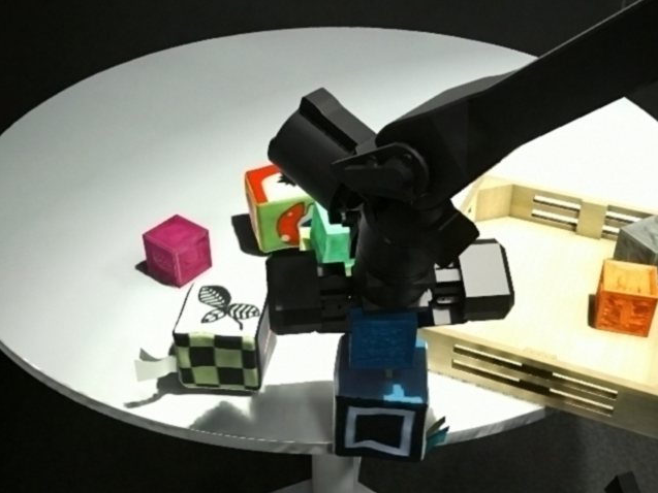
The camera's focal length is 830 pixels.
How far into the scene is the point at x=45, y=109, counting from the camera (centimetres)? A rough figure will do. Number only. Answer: 130
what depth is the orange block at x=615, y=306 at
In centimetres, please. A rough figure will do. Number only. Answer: 85
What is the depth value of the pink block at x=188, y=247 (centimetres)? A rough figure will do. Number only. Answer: 93
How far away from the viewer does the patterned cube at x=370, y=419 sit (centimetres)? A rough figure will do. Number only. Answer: 70
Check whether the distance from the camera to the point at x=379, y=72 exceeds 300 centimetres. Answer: Nope.
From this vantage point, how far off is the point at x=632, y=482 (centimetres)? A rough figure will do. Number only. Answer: 69
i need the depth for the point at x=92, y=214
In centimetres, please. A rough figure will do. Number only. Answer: 107
